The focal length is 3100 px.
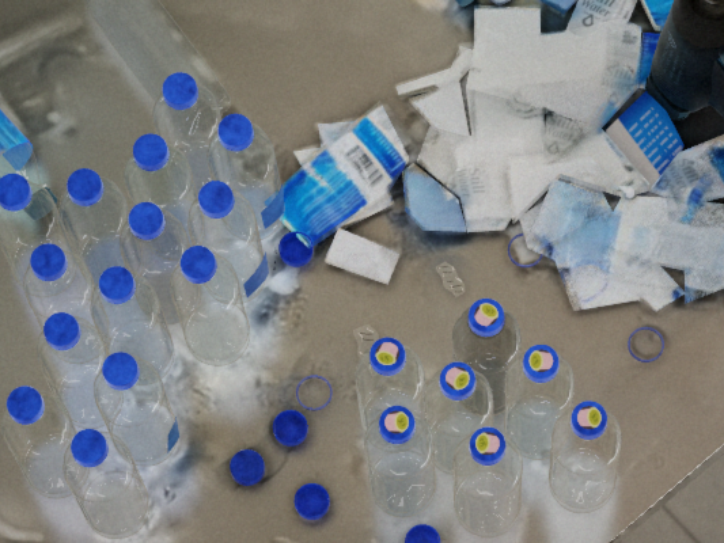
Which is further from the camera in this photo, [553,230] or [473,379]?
[553,230]

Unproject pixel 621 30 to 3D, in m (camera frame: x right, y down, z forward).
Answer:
(0.227, -0.211, 2.707)

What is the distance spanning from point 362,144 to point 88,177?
302 mm

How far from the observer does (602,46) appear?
2.703 meters

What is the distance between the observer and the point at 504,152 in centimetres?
267.9

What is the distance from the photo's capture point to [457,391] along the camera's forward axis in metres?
2.411

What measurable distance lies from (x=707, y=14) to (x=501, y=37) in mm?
269

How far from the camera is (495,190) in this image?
2668mm

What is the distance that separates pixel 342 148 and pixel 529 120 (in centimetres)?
16.3

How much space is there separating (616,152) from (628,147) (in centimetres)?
1.5

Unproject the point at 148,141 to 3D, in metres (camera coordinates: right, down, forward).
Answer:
(-0.171, -0.104, 2.486)

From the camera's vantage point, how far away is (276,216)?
2630 mm

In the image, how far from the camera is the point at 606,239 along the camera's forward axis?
265.1 centimetres

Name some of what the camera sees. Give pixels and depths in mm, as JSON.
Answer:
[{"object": "blue printed label", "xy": [351, 183], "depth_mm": 2674}, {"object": "stickered water bottle", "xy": [576, 486], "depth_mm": 2495}, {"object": "plastic bottle", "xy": [155, 439], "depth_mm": 2538}, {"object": "white label scraps", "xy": [504, 188], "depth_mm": 2668}, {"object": "loose blue cap", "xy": [302, 255], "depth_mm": 2664}]

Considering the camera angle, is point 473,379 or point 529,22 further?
point 529,22

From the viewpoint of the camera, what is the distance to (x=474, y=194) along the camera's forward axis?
2.668 m

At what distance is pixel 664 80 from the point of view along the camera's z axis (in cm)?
263.5
